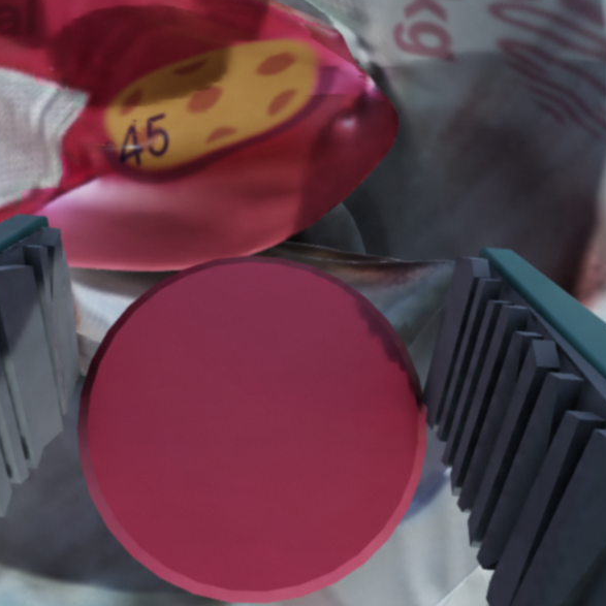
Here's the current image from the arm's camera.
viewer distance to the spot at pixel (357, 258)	0.196 m
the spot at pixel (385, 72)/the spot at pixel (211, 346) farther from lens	the spot at pixel (385, 72)
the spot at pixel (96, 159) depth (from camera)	0.213 m
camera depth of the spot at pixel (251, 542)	0.070 m
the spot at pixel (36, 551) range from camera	0.133 m
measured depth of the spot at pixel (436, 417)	0.074 m
